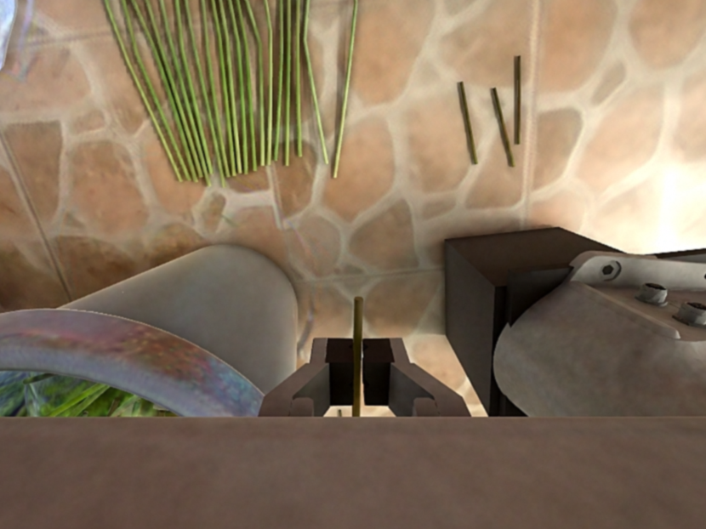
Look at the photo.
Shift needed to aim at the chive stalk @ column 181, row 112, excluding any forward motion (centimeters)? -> 18.2 centimeters left, 10.8 centimeters up.
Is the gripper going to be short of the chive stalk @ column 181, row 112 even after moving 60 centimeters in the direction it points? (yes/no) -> No.
